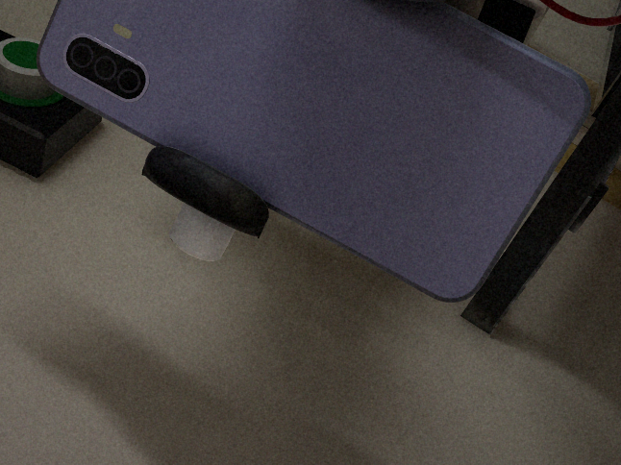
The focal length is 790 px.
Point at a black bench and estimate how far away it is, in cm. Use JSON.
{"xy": [498, 296], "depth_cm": 38.2}
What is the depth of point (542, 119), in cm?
21.3
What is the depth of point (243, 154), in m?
0.230
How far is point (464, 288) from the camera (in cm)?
22.5
